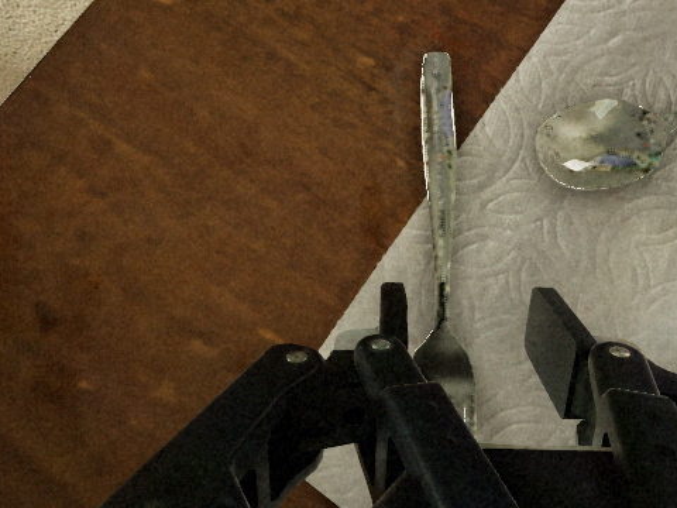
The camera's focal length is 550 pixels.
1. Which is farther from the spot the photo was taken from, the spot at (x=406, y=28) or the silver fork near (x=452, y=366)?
The spot at (x=406, y=28).
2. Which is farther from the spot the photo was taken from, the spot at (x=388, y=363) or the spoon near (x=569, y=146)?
The spoon near (x=569, y=146).
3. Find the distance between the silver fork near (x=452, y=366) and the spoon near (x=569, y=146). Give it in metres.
Roughly 0.103 m.
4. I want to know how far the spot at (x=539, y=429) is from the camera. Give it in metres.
Roughly 0.208 m.
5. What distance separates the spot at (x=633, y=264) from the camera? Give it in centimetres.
Roughly 21.9 cm.
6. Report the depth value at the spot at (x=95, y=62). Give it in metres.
Roughly 0.251 m.
